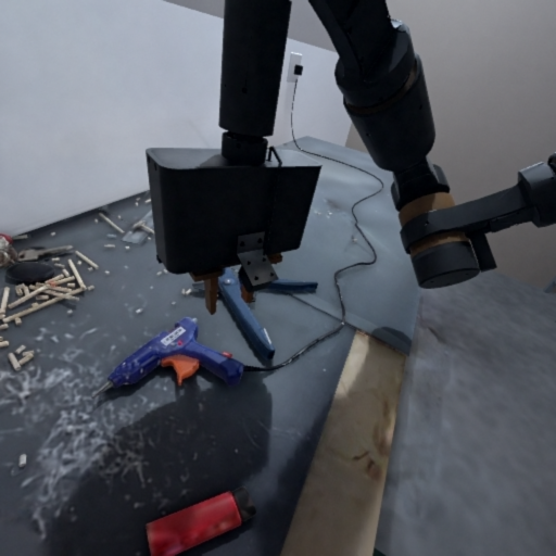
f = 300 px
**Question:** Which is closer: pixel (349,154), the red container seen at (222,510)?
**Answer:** Out of pixel (349,154) and the red container seen at (222,510), closest to the camera is the red container seen at (222,510).

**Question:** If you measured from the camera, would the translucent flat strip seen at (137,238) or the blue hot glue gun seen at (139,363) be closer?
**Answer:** Measured from the camera, the closer of the translucent flat strip seen at (137,238) and the blue hot glue gun seen at (139,363) is the blue hot glue gun.

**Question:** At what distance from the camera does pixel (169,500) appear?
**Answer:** Pixel (169,500) lies at roughly 245 mm from the camera.

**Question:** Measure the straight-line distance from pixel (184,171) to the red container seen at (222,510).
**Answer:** The straight-line distance between pixel (184,171) and the red container seen at (222,510) is 256 mm.

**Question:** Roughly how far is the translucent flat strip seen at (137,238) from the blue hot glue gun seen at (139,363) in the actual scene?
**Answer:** The actual distance between the translucent flat strip seen at (137,238) and the blue hot glue gun seen at (139,363) is close to 283 mm.

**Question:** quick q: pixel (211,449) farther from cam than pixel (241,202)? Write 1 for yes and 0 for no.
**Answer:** 1

